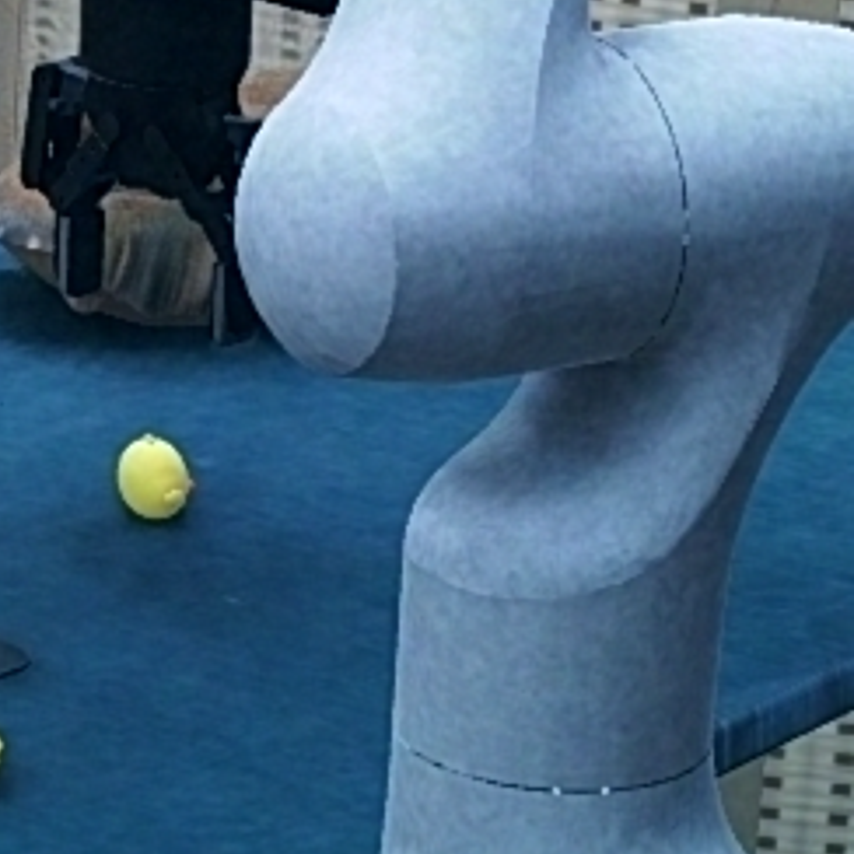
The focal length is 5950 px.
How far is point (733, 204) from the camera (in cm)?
195.9
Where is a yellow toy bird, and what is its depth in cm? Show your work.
Pixel: (148, 495)
Endpoints: (126, 451), (181, 507)
Apparent size = sqrt((181 - 126)^2 + (507 - 451)^2) = 78 px
Actual size ≈ 3.5 cm
Distance = focal length * actual size / apparent size = 5950 * 3.5 / 78 = 267.0 cm
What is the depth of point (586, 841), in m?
2.01
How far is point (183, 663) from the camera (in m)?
2.53
